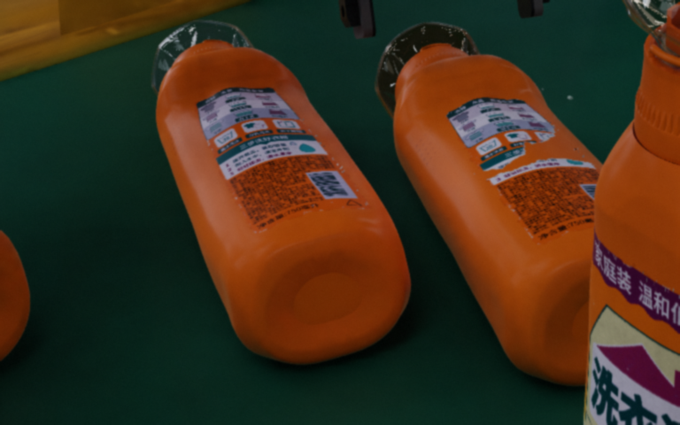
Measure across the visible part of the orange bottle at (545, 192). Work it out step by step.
Actual size ≈ 8.2 cm
Opposite edges: (448, 246), (600, 162)
Apparent size = √((600 - 448)² + (246 - 162)²) = 174 px
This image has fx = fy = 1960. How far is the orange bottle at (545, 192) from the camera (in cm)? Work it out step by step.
Depth = focal length · actual size / apparent size = 1960 · 8.2 / 174 = 92.4 cm
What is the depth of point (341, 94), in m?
1.166
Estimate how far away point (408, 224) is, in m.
1.018
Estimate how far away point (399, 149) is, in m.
1.013
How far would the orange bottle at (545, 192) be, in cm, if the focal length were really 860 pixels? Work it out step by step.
Depth = focal length · actual size / apparent size = 860 · 8.2 / 174 = 40.5 cm
